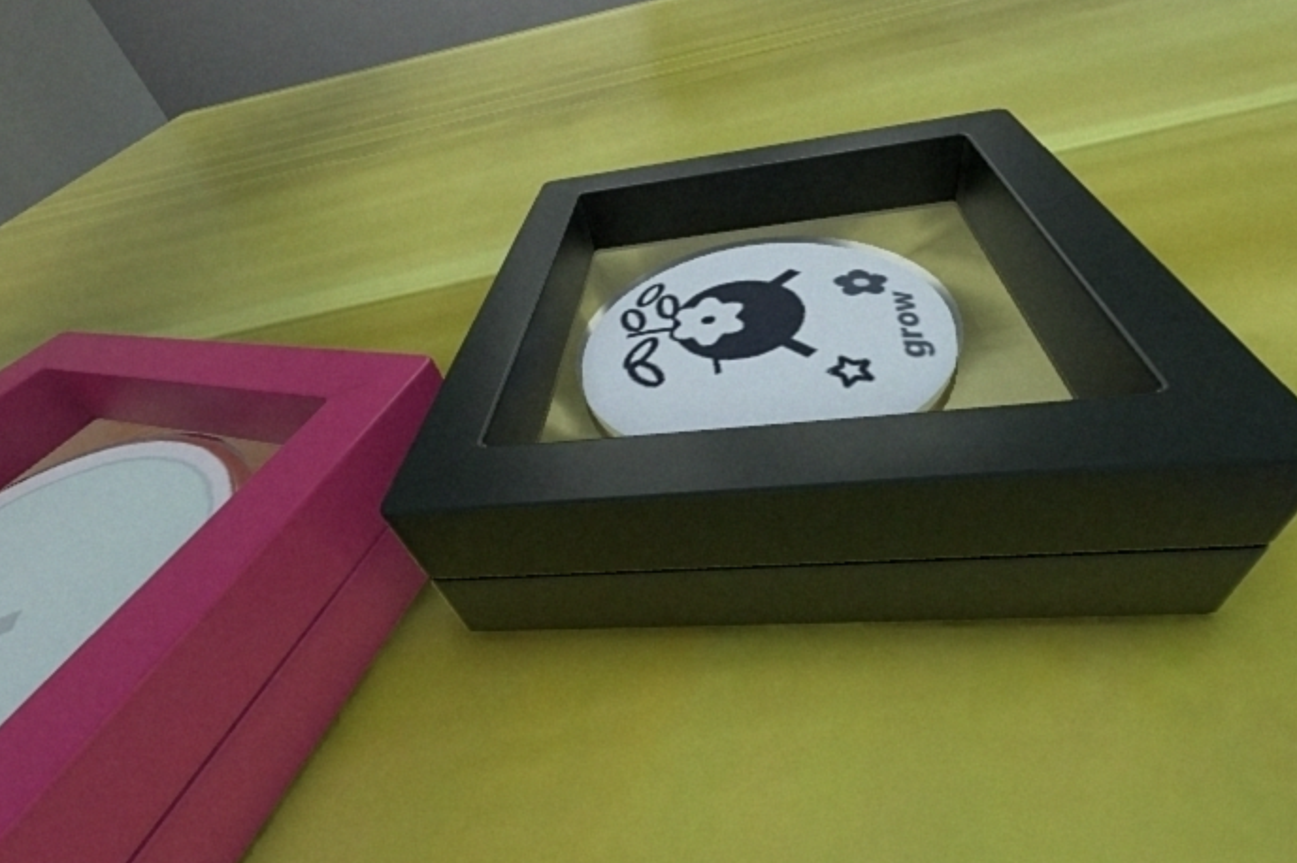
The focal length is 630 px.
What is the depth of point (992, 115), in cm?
8.4
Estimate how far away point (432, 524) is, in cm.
5.1
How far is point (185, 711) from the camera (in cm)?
4.6
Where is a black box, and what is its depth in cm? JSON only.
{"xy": [919, 485], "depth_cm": 4.3}
